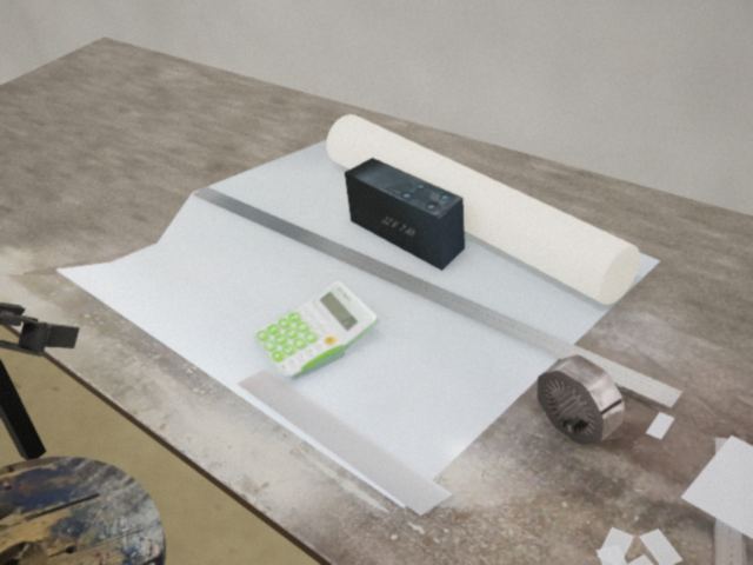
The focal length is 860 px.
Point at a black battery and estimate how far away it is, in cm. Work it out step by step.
Position in the image: (401, 197)
Endpoints: (346, 180), (464, 239)
Size in the image = sqrt((464 - 346)**2 + (239 - 180)**2) = 132 px
Real size ~ 21.4 cm
Depth = focal length * real size / size in the image = 860 * 21.4 / 132 = 139.4 cm
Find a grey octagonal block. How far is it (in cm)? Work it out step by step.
Position in the image: (598, 394)
Endpoints: (556, 362), (605, 437)
Size in the image = sqrt((605 - 556)**2 + (437 - 362)**2) = 90 px
Real size ~ 10.1 cm
Depth = focal length * real size / size in the image = 860 * 10.1 / 90 = 96.5 cm
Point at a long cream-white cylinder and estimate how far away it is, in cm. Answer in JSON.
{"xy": [572, 247], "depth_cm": 119.0}
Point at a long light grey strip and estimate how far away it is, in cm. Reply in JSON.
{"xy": [300, 409], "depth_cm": 110.3}
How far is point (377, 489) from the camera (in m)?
0.996
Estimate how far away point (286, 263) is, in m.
1.357
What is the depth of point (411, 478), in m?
1.000
